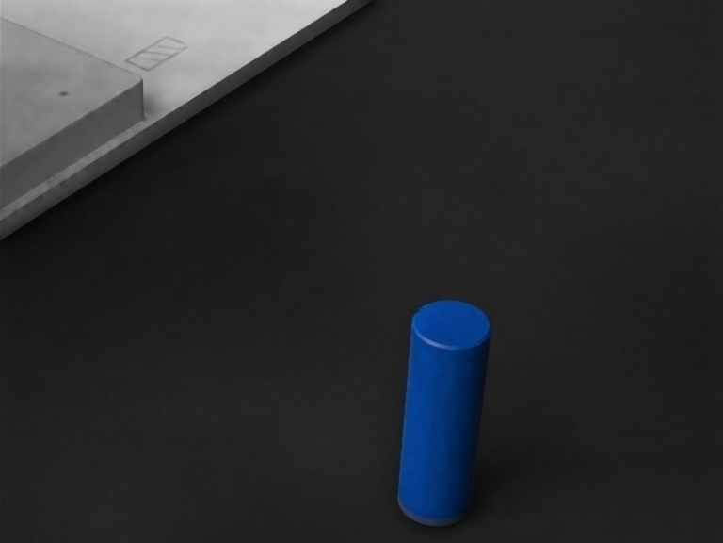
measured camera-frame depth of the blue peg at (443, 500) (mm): 384
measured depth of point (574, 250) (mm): 475
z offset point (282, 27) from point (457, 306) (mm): 180
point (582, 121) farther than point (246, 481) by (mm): 130
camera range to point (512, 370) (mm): 434
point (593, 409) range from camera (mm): 423
